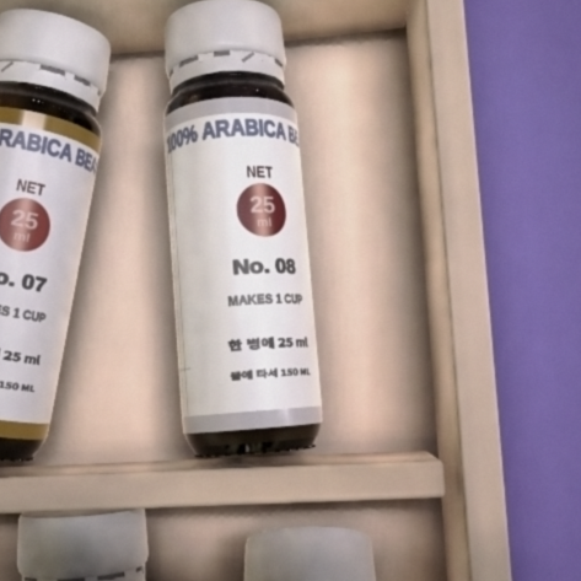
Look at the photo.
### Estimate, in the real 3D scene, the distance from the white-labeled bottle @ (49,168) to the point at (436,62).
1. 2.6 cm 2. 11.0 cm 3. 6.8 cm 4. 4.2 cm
3

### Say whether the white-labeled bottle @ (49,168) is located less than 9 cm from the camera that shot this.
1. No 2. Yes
1

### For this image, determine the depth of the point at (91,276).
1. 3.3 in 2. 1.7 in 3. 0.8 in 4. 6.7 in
4

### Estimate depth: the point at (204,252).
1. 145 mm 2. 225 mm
1

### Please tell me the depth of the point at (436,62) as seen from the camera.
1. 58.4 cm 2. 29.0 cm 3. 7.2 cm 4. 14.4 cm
4

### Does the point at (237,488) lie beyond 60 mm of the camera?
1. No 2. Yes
2

